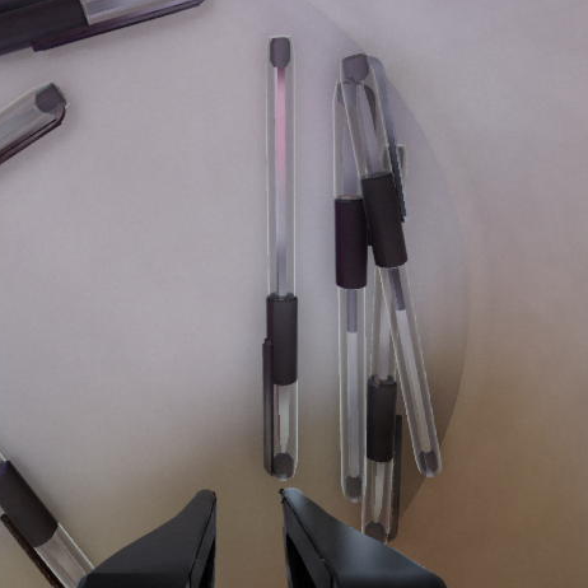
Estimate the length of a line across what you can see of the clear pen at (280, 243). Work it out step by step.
Actual size ≈ 14.9 cm
Edge pixels: (280, 35), (280, 480)
Size in pixels = 480 - 35 = 445 px
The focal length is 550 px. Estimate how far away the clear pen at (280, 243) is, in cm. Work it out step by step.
Depth = focal length * actual size / size in pixels = 550 * 14.9 / 445 = 18.4 cm
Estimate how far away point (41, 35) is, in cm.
15.5
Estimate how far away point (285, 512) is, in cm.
15.2
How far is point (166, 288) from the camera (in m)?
0.185
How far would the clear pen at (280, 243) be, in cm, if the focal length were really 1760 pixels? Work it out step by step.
Depth = focal length * actual size / size in pixels = 1760 * 14.9 / 445 = 58.9 cm
